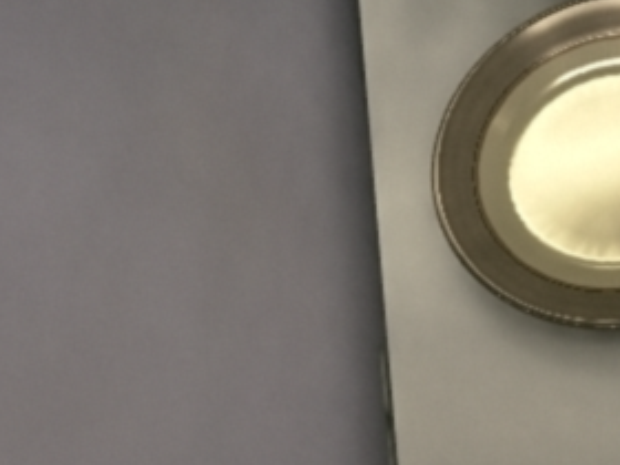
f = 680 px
Q1. Depth estimate for the point at 224,127, please.
A1. About 14.9 inches

Q2. Does the gap between the lens and the point at 182,315 exceed 6.8 inches? (Y/N)
A2. Y

Q3. What depth would a depth sensor at the camera report for the point at 583,204?
A3. About 15.8 inches

